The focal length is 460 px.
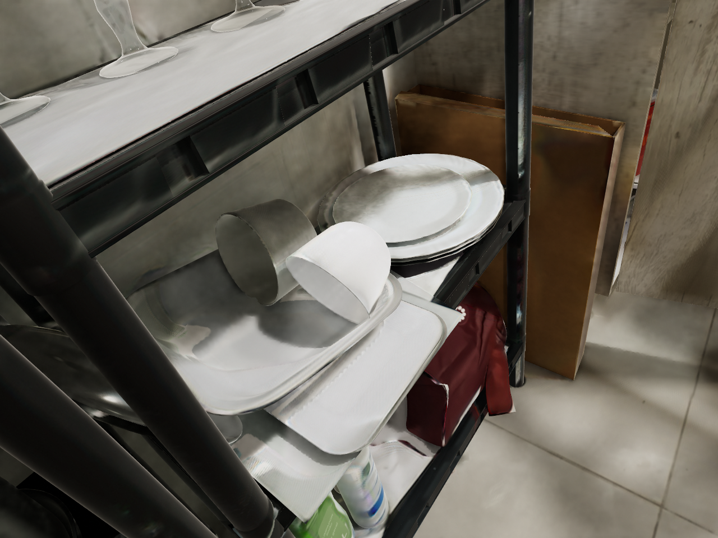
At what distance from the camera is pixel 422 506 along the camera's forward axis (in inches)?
28.13

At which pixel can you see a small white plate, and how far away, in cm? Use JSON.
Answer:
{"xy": [402, 190], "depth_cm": 72.6}

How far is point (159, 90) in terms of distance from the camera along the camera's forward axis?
322mm

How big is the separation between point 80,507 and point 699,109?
0.92 meters

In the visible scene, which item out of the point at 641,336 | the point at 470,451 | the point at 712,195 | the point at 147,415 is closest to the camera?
the point at 147,415

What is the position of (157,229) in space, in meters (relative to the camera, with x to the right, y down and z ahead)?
(-0.248, -0.049, 0.565)

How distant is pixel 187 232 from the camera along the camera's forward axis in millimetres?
599

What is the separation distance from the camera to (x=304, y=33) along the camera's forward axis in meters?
0.37

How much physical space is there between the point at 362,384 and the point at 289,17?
1.206 feet

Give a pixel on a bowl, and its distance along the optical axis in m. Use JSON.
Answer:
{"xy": [269, 226], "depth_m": 0.510}

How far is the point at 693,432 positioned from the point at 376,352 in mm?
728

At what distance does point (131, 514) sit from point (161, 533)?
3.6cm

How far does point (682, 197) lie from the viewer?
2.455 ft

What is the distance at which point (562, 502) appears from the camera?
812 millimetres

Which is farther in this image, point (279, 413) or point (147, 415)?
point (279, 413)

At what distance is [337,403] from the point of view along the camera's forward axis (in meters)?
0.47

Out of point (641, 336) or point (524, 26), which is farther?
point (641, 336)

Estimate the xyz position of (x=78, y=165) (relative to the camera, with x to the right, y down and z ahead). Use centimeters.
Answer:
(-14.5, -5.3, 23.8)

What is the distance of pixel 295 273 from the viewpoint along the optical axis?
0.53m
